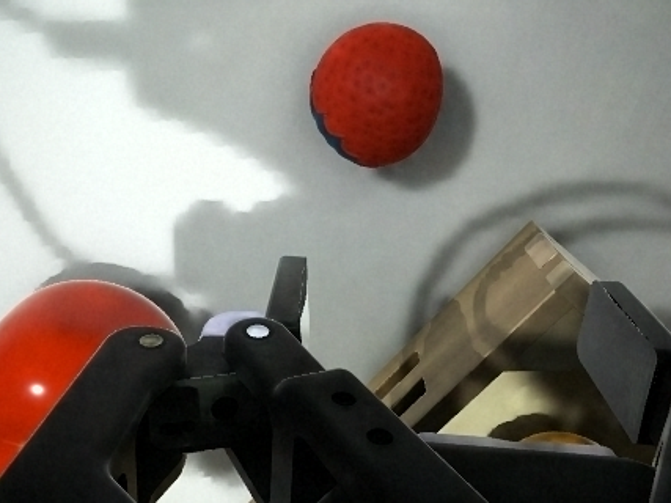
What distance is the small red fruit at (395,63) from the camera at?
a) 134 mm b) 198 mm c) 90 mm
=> b
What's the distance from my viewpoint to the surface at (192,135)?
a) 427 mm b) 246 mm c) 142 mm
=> b
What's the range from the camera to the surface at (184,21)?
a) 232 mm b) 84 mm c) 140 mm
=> a
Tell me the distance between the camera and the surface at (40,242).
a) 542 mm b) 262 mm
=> b
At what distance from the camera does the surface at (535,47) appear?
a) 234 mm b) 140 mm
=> a
